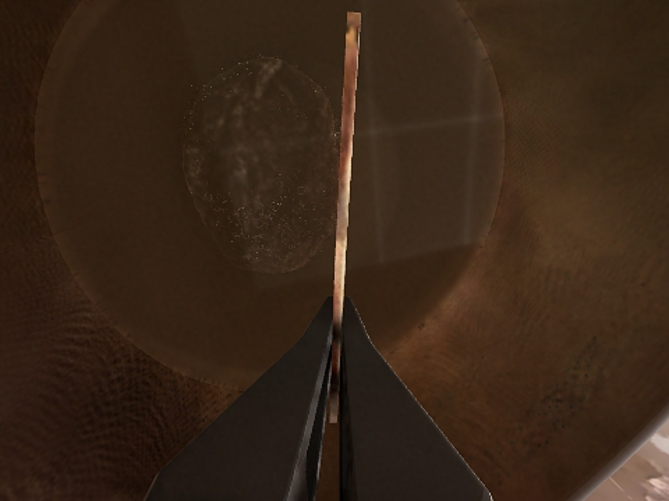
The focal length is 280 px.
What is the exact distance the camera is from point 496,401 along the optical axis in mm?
111

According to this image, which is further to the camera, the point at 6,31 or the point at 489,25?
the point at 489,25

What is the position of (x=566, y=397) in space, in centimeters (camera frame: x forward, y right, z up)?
(9.5, 8.2, -5.1)

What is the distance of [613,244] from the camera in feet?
0.309

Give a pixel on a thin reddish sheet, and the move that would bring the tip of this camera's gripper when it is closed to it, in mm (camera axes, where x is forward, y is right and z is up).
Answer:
[349,105], offset (-46, 1, 58)

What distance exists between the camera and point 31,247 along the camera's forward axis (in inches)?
3.74

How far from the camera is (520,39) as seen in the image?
0.315 feet

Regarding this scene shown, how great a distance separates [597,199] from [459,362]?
8.6 cm

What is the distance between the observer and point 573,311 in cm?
10.2

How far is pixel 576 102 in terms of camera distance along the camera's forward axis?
0.095m

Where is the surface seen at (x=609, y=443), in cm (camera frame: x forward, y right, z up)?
(8.3, 8.5, -5.9)

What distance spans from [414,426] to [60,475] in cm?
11.3

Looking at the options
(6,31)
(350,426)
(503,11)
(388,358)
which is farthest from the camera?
(388,358)

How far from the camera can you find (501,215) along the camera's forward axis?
133 mm

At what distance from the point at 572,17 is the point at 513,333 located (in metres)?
0.113

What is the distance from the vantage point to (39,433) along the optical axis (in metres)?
0.089

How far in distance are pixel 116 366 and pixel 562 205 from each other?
18.7 centimetres
